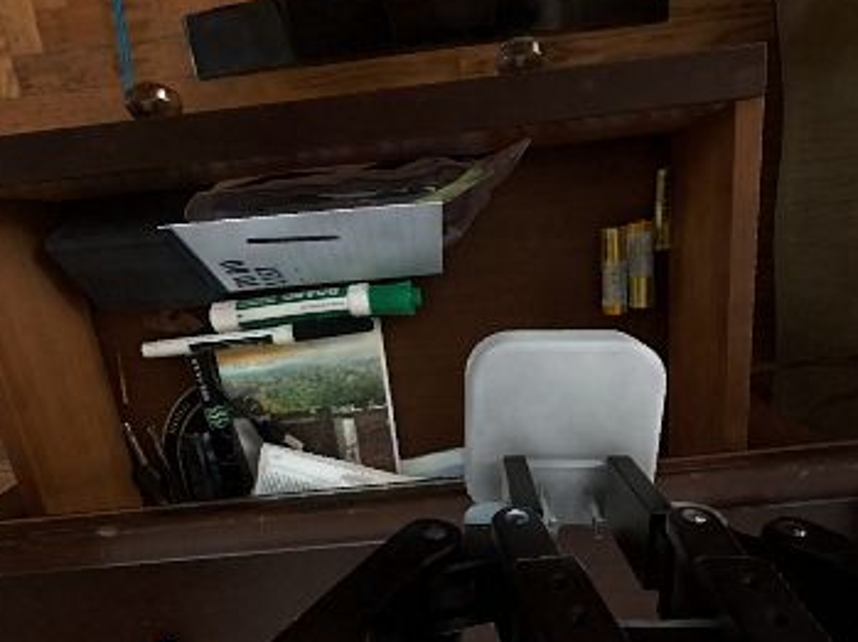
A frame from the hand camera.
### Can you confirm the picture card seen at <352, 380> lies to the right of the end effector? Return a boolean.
false

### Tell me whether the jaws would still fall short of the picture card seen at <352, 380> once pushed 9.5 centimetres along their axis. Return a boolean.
true

